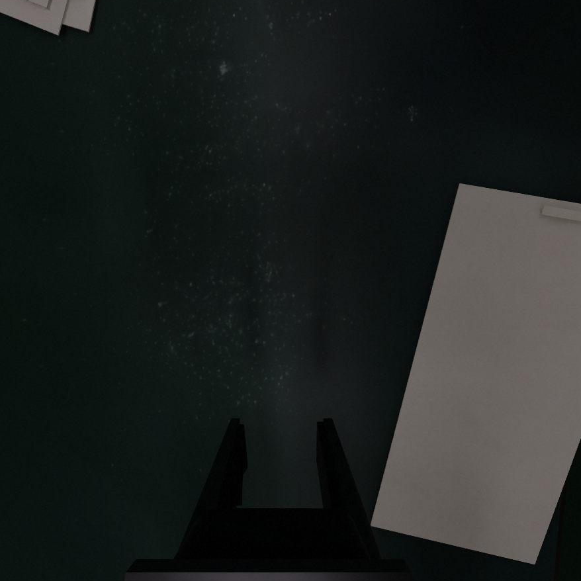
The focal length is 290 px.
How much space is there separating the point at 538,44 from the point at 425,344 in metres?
0.16

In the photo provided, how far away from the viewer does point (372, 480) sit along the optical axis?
0.618 ft

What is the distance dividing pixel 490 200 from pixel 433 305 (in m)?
0.06

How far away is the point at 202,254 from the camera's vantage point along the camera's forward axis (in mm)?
169

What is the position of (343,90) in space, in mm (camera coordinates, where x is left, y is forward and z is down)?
(-28, 148, -106)

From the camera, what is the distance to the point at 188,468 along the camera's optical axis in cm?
19.5

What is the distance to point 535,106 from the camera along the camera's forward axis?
145mm

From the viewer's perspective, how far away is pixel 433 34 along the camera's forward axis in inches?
5.56

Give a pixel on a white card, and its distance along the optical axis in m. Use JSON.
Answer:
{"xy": [535, 294], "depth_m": 0.159}

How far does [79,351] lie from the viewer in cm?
18.5

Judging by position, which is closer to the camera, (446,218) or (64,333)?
(446,218)

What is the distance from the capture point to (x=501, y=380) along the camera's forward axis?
0.17 m

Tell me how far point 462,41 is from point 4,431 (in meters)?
0.36

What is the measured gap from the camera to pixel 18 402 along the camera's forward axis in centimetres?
19.4

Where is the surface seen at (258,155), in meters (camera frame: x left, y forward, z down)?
(0.018, 0.157, -0.076)

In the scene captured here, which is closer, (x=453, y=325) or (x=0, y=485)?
(x=453, y=325)

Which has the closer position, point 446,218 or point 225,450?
point 225,450

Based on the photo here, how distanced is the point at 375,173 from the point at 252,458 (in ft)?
0.62
